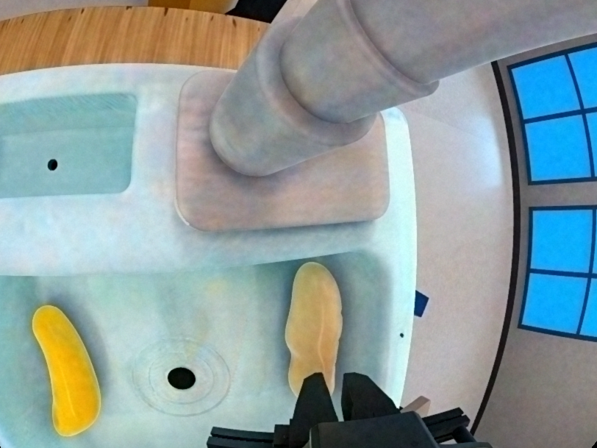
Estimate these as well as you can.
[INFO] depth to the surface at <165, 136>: 7.3 cm
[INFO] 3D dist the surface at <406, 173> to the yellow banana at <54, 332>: 19.3 cm
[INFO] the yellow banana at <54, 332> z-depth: 7.9 cm
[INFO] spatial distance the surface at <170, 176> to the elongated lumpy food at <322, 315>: 10.4 cm
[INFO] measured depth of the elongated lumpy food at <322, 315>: 13.7 cm
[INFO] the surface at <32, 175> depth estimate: 7.4 cm
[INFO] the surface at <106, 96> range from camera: 6.3 cm
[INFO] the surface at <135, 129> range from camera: 6.8 cm
